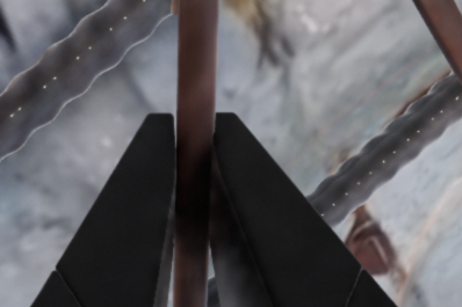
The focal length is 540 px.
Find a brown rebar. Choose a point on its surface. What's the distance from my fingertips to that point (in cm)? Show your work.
Where the fingertips would meet: at (184, 136), depth ≈ 8.9 cm
Brown rebar: at (339, 194), depth ≈ 14.2 cm
Ahead = object depth - fingertip depth = 14.2 - 8.9 = 5.3 cm
Right of the fingertips ≈ 4.3 cm
Down from the fingertips ≈ 1.8 cm
Distance = sqrt(ahead^2 + right^2 + down^2) = sqrt(5.3^2 + 4.3^2 + 1.8^2) = 7.1 cm
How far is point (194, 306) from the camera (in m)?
0.086
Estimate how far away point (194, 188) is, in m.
0.079
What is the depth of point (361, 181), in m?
0.143
